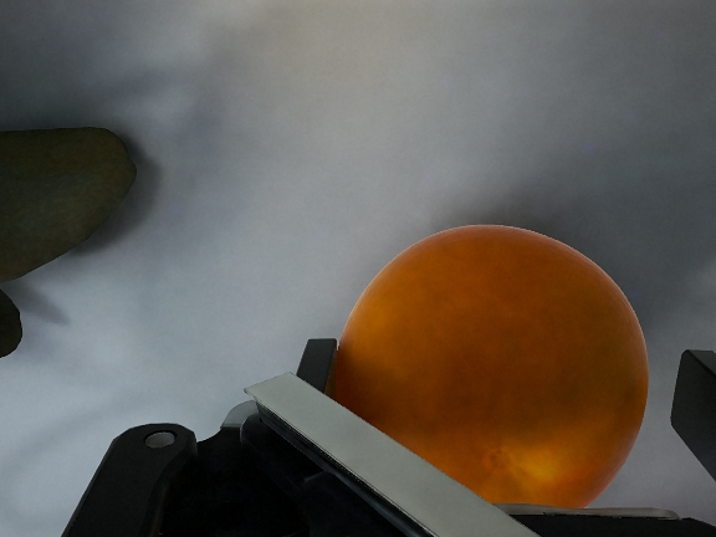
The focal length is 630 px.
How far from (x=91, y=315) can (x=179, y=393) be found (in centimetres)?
3.5

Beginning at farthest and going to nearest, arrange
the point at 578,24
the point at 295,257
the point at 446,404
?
the point at 295,257, the point at 578,24, the point at 446,404

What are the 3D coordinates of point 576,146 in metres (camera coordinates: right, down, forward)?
(0.059, -0.033, 0.168)

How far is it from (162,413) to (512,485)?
4.65 inches

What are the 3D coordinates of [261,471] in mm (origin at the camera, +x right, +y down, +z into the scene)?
(-16, 35, 108)

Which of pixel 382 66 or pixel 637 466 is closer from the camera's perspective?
pixel 382 66

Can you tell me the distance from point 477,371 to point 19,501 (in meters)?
0.174

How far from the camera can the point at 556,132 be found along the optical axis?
167 millimetres

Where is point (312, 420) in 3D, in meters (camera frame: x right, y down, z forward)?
(-0.007, 0.024, 0.098)

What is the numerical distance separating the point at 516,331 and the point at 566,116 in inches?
2.86

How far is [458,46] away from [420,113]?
0.019m

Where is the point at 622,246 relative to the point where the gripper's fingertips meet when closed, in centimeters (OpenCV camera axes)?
(3.7, -3.0, 0.7)

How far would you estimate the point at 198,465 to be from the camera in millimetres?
108

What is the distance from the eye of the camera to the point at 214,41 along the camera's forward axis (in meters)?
0.165

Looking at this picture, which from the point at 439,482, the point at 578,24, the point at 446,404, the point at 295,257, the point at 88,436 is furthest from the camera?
the point at 88,436

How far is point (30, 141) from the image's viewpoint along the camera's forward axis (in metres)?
0.170

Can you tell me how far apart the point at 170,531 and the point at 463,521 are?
56 millimetres

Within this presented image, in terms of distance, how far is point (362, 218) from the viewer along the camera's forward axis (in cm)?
17.7

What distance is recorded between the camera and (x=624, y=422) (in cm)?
12.7

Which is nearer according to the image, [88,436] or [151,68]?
[151,68]

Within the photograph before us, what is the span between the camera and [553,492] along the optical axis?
0.126 m

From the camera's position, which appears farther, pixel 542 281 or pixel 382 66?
pixel 382 66

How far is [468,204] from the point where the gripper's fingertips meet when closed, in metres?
0.043

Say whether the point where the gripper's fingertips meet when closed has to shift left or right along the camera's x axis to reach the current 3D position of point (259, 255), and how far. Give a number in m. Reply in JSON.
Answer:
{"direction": "left", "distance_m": 0.066}

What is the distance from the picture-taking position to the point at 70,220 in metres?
0.152

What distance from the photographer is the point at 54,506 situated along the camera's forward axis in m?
0.214

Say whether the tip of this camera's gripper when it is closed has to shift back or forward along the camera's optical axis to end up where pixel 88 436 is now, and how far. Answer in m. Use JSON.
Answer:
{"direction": "forward", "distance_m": 0.036}
